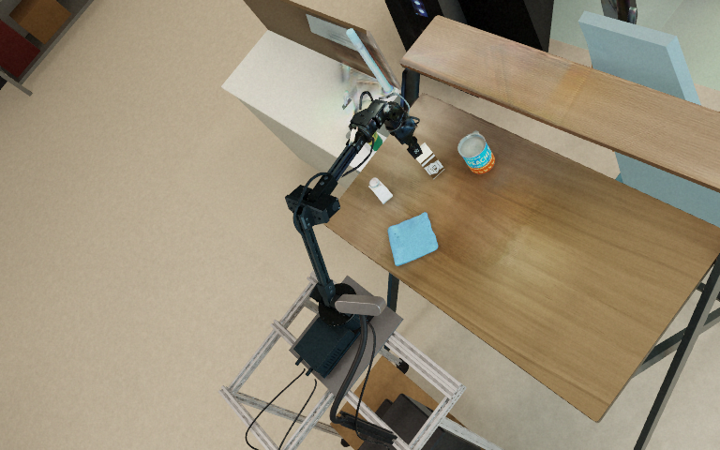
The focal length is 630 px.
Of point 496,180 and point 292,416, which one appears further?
point 292,416

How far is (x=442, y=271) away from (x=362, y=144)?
0.356 metres

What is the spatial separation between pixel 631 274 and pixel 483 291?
0.300 meters

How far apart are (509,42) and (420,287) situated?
62.6cm

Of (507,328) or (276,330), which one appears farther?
(276,330)

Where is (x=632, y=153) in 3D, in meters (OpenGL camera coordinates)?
(0.539, 0.142, -1.238)

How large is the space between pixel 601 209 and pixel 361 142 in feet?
1.727

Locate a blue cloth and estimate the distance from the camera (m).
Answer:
[411,243], 1.493 m

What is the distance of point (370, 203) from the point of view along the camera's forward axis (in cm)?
161.4

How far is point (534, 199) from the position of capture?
1.404 m

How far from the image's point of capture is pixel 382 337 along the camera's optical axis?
56.02 inches

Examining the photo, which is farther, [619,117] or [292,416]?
[292,416]

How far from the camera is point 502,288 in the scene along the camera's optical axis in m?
1.347

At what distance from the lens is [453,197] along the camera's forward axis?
1.507m

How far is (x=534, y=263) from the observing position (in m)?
1.337

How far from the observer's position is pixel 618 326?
120.4 centimetres

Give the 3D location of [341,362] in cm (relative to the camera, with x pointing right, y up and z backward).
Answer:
(-4.2, -31.7, -144.5)

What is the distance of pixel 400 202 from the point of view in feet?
5.159

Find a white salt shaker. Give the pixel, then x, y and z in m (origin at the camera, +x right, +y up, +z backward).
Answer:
(384, 192), at (0.062, 0.081, -1.570)
